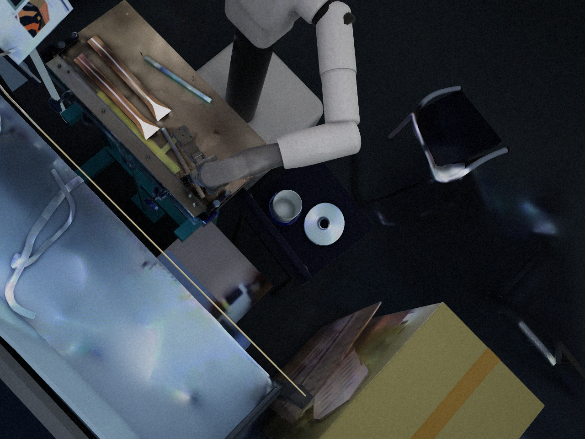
<question>how far away is the cardboard offcut at <331, 398> from the loose white strip at <23, 259>
Answer in cm.</question>
<answer>101 cm</answer>
<question>Which is farther out, the white tape roll at <321, 234> or the cardboard offcut at <331, 398>?</question>
<answer>The white tape roll</answer>
<question>Work out how far the surface at <348, 211> is from the white tape roll at <321, 234>. Answer in cm.</question>
<answer>14 cm</answer>
<question>Work out which of the surface at <348, 211> and the surface at <478, 339> is closer to the camera.</question>
<answer>The surface at <478, 339></answer>
